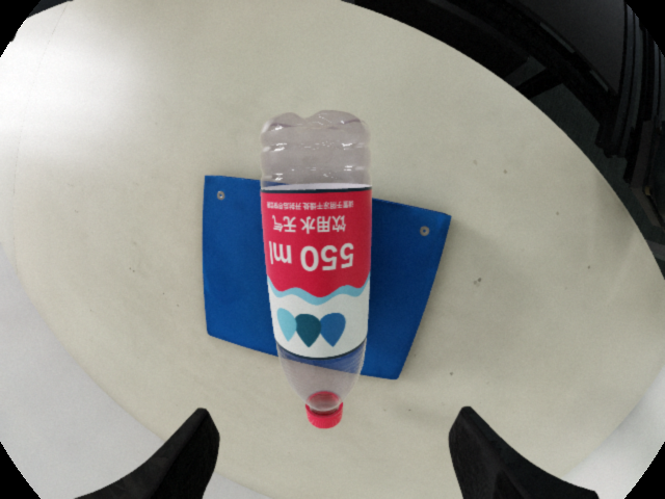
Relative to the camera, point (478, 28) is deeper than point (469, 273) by 4.5 in.
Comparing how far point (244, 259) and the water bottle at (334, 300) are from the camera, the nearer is the water bottle at (334, 300).
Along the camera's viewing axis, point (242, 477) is 13.0 in out.
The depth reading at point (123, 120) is 8.1 in.
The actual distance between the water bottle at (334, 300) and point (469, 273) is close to 5.1 in.
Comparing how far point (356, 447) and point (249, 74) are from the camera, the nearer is point (249, 74).
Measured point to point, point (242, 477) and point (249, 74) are 23.0 in apart.
